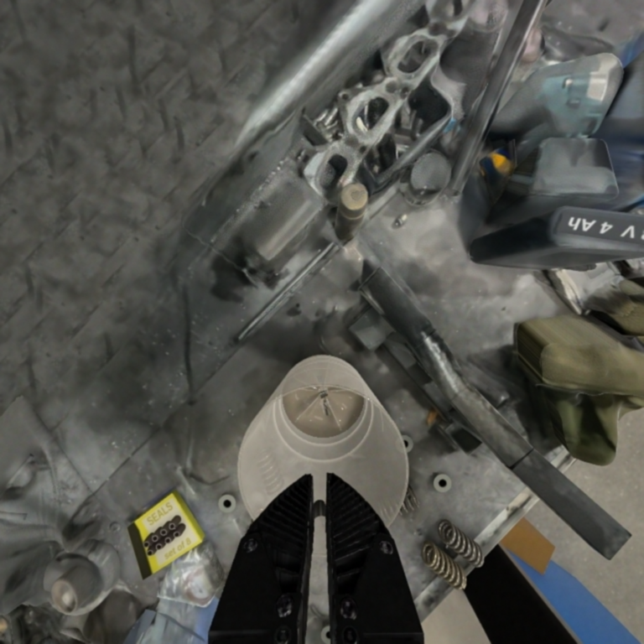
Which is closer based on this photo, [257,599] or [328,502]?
[257,599]

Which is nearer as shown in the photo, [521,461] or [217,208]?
[521,461]

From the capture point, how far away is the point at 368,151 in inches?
10.76

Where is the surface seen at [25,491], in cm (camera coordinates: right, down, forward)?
(-41.2, 23.6, 28.7)

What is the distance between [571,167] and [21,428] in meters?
0.774

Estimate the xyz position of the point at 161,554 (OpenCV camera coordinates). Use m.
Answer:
(-0.223, 0.323, 0.287)

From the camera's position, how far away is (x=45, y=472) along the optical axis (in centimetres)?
29.0

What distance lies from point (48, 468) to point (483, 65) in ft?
2.669

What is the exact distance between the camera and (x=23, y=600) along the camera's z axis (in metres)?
0.269

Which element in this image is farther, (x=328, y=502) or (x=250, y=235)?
(x=250, y=235)

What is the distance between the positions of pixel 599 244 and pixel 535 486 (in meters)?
0.228

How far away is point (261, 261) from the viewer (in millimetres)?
278

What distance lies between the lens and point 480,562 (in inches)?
10.69

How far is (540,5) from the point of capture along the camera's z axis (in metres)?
0.223

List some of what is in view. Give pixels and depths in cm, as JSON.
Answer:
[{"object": "brownish cylindrical punch", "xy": [347, 215], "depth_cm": 24.8}, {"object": "long dark grey bar", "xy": [371, 328], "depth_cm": 28.5}, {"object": "cordless impact wrench", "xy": [579, 103], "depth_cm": 23.7}, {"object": "olive green rag", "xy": [602, 345], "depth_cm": 23.6}]

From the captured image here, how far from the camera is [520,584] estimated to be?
47.5cm

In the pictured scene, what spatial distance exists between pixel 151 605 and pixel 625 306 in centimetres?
77.2

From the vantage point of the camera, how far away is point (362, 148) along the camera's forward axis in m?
0.272
